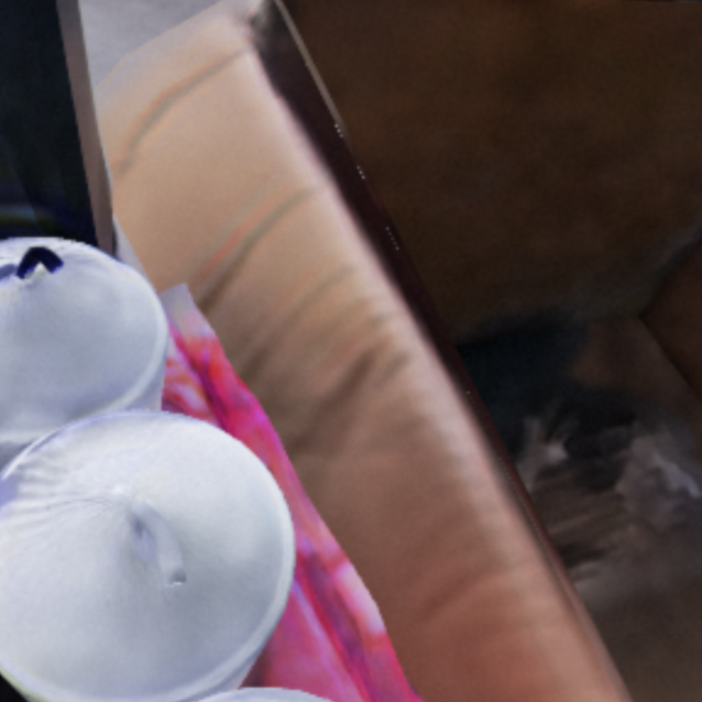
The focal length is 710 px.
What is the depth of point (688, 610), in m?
0.479
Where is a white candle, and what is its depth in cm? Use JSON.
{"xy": [57, 576], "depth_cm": 7.7}
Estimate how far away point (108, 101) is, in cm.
32.5
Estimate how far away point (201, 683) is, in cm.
7.8
